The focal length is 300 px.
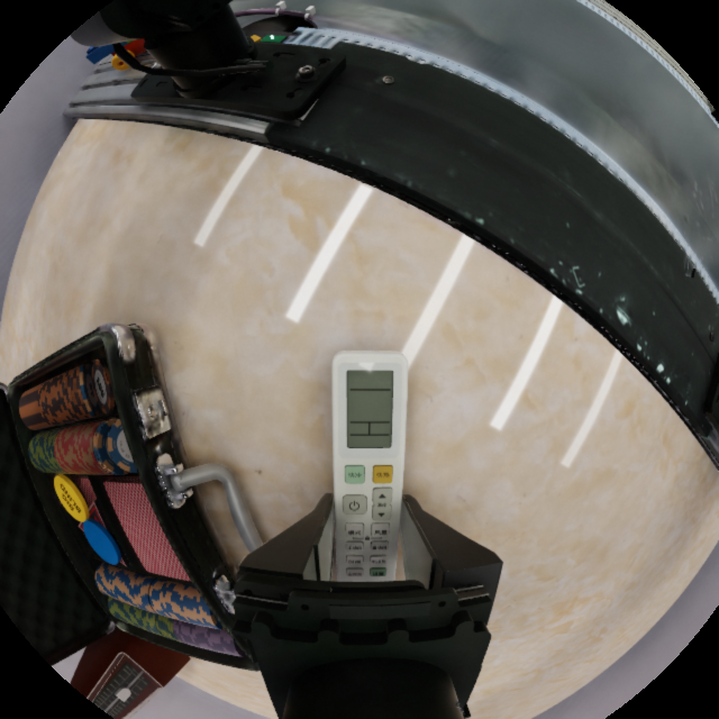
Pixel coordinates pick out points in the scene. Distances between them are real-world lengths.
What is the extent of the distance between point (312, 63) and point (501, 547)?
0.36m

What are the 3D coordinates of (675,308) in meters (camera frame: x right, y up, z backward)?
(0.254, 0.041, -0.142)

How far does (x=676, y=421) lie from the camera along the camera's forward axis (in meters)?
0.15

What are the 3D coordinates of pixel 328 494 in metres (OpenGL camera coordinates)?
(-0.017, -0.074, -0.151)

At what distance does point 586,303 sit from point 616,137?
0.544ft

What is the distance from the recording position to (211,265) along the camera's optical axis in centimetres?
16.4

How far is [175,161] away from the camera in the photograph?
159 millimetres

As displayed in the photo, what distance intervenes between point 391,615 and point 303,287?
0.15 meters

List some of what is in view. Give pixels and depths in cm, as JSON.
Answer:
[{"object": "yellow round disc", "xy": [78, 511], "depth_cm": 16.0}, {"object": "white remote control", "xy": [358, 453], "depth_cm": 14.0}, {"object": "blue round disc", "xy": [103, 551], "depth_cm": 16.3}]

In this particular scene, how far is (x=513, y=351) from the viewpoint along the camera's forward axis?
0.518 ft

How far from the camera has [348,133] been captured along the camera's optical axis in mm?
149

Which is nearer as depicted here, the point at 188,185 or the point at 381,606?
the point at 381,606

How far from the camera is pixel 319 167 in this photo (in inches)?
6.12

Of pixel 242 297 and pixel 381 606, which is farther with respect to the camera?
pixel 242 297

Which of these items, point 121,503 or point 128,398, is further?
point 121,503

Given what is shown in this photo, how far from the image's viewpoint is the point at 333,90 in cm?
14.6

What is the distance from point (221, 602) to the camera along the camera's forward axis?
0.476ft

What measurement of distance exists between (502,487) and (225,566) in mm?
203
